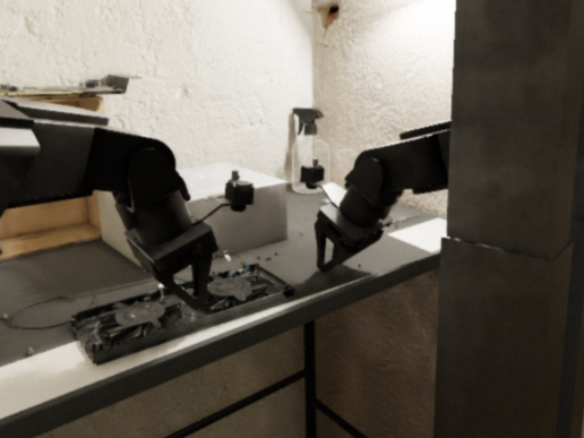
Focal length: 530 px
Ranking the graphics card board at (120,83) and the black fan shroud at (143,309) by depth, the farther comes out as the graphics card board.
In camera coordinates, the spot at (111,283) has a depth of 76.0 cm.
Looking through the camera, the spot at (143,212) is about 53.9 cm away.
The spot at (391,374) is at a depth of 121.6 cm.
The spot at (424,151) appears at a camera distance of 60.2 cm.
